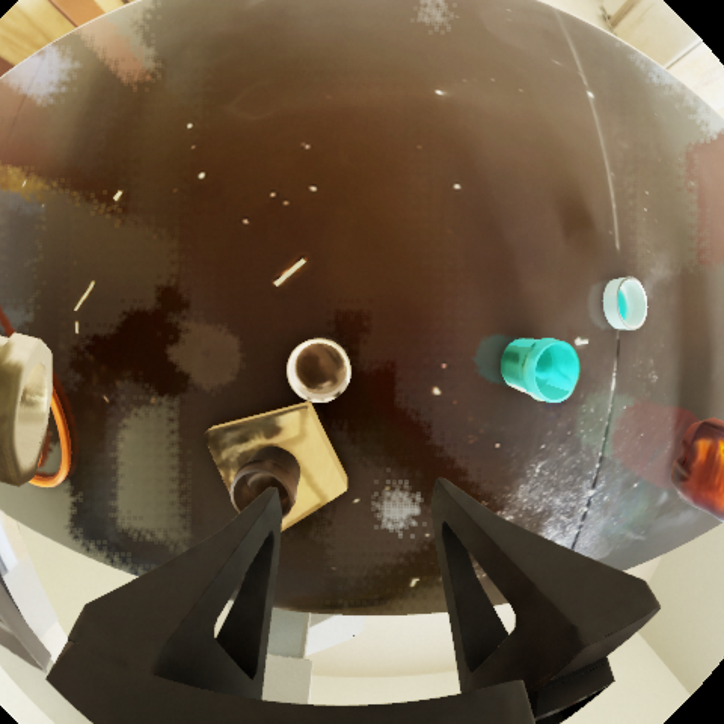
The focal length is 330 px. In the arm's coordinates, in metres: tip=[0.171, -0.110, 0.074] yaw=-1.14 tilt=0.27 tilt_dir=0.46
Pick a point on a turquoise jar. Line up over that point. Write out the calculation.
Turquoise jar: pixel (524, 364)
Going straight down, the gripper lands at: (352, 422)
Error right in the image ≈ 0.093 m
Error up in the image ≈ 0.037 m
Image right, in the arm's axes = (cos(yaw), sin(yaw)) = (cos(-1.14), sin(-1.14)) = (0.418, -0.909)
Image up, in the arm's axes = (-sin(yaw), cos(yaw)) = (0.909, 0.418)
Move = error right × image right + error up × image up = 0.093 × (0.418, -0.909) + 0.037 × (0.909, 0.418) = (0.073, -0.069) m
Target = tip + move = (0.171, -0.110) + (0.073, -0.069) = (0.244, -0.179) m
Length of the move = √(0.073² + (-0.069)²) = 0.100 m
Lined up before the move (within 0.02 m)? 0.100 ≥ 0.02, so no
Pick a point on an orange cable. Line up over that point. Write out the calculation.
Orange cable: pixel (65, 441)
Going straight down, the gripper lands at: (352, 422)
Error right in the image ≈ -0.229 m
Error up in the image ≈ -0.021 m
Image right, in the arm's axes = (cos(yaw), sin(yaw)) = (cos(-1.14), sin(-1.14)) = (0.418, -0.909)
Image up, in the arm's axes = (-sin(yaw), cos(yaw)) = (0.909, 0.418)
Move = error right × image right + error up × image up = -0.229 × (0.418, -0.909) + (-0.021) × (0.909, 0.418) = (-0.115, 0.199) m
Target = tip + move = (0.171, -0.110) + (-0.115, 0.199) = (0.056, 0.089) m
Length of the move = √((-0.115)² + 0.199²) = 0.230 m
Lined up before the move (within 0.02 m)? 0.230 ≥ 0.02, so no
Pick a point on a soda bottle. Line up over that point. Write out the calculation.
Soda bottle: pixel (705, 438)
Going straight down, the gripper lands at: (352, 422)
Error right in the image ≈ 0.316 m
Error up in the image ≈ -0.035 m
Image right, in the arm's axes = (cos(yaw), sin(yaw)) = (cos(-1.14), sin(-1.14)) = (0.418, -0.909)
Image up, in the arm's axes = (-sin(yaw), cos(yaw)) = (0.909, 0.418)
Move = error right × image right + error up × image up = 0.316 × (0.418, -0.909) + (-0.035) × (0.909, 0.418) = (0.100, -0.302) m
Target = tip + move = (0.171, -0.110) + (0.100, -0.302) = (0.271, -0.412) m
Length of the move = √(0.100² + (-0.302)²) = 0.318 m
Lined up before the move (within 0.02 m)? 0.318 ≥ 0.02, so no
